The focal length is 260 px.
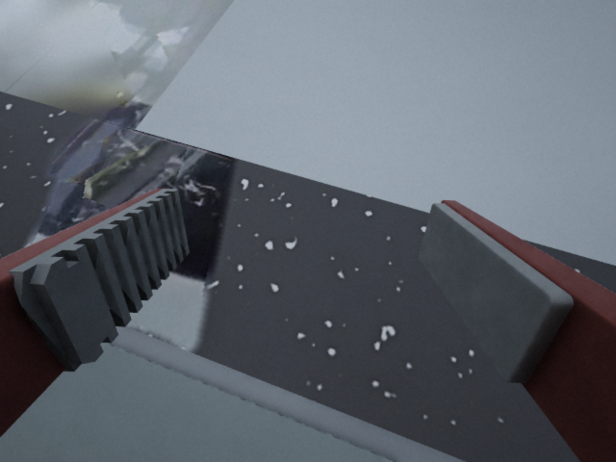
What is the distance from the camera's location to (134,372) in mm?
320

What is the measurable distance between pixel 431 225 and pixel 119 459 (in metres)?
0.412

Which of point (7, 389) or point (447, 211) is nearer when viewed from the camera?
point (7, 389)

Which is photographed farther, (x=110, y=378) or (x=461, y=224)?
(x=110, y=378)

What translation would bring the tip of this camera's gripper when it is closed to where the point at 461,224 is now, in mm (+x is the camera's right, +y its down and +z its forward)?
(35, 0, -18)

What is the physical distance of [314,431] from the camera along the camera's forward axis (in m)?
0.297

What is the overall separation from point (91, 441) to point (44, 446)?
2.04 inches

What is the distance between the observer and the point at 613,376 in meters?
0.031

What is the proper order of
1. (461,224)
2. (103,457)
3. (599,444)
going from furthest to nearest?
(103,457), (461,224), (599,444)

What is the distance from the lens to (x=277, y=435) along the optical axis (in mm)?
295

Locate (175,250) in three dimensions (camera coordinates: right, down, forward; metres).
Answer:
(-0.037, 0.005, 0.072)

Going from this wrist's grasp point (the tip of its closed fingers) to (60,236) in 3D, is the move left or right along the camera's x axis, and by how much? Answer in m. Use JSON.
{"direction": "left", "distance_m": 0.042}

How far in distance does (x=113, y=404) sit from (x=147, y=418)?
0.151 ft

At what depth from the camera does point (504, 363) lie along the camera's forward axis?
0.044m

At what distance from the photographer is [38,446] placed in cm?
29.3

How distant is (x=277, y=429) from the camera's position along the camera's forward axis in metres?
0.298

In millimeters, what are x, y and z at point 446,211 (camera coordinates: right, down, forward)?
(35, -5, 66)

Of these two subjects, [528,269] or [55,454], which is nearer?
[528,269]

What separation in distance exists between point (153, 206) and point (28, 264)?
0.086ft

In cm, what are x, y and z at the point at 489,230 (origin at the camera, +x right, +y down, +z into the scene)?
(3.8, 0.0, 5.4)

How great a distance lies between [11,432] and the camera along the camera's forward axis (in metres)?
0.297

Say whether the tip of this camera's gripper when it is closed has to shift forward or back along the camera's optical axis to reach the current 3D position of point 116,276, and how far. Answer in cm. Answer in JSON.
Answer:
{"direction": "back", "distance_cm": 2.6}

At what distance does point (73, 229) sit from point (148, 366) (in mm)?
358

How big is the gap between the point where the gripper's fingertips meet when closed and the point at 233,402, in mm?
321

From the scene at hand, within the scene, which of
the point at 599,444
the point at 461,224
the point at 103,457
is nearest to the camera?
the point at 599,444

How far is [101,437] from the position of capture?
0.295m

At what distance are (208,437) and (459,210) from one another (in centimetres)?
36.4
